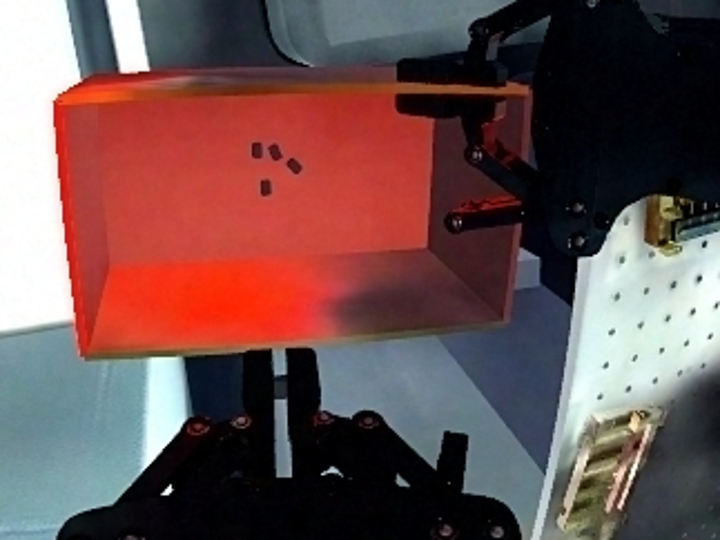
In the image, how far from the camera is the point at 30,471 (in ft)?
1.334

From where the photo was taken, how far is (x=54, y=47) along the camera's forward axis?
0.277 m

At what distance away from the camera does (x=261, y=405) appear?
15.5cm

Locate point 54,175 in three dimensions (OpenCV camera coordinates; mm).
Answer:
(-156, -48, 300)

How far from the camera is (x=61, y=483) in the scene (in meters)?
0.399

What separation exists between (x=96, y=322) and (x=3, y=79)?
0.486ft

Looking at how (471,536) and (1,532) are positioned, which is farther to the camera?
(1,532)

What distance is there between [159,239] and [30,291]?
0.101 meters

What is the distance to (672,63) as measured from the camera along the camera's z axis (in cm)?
15.9

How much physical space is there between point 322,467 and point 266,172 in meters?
0.162

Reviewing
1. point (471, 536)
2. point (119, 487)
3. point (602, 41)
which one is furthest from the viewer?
point (119, 487)

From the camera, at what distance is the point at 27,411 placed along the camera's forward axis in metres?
0.477

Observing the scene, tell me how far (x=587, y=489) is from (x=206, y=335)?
33.5cm

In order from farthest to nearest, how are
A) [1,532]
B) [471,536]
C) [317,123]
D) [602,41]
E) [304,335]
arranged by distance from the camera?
[1,532] → [317,123] → [304,335] → [602,41] → [471,536]

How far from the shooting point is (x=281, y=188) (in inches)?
11.24

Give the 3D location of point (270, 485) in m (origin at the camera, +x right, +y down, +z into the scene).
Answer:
(-0.017, 0.044, 0.126)

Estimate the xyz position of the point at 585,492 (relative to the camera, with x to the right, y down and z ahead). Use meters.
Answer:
(0.167, 0.161, 0.433)

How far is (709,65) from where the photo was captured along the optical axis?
15.4 centimetres

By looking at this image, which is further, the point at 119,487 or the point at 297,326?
the point at 119,487

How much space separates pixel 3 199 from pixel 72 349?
0.318 m

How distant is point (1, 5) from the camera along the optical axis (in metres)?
0.261

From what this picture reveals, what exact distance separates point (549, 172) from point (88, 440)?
0.401m

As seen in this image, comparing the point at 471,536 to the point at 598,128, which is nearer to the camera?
the point at 471,536
